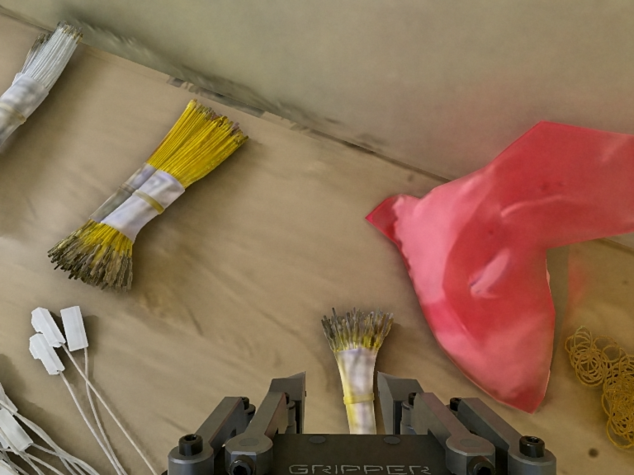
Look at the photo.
How close are the fingertips to the capped wire @ x=38, y=321, distance-wise?
193 mm.
Give the lateral move that would center the gripper on the spot at x=625, y=417.
Right: 166 mm.
What's the left-right and up-down distance between where the gripper is pointing and the spot at x=364, y=322?
Right: 16 mm and up: 13 mm.
aim check on the spot at x=499, y=263, tolerance 40 mm
(Y/N)
N.
What is the depth gap between the gripper fingertips and the spot at x=364, y=322, along the approach direction only?
61 mm.
How far must the end effector move forward until its tips are level with the spot at x=625, y=417?
53 mm.
camera view, up or down, to get the fingers pointed at the spot at x=625, y=417
Down.
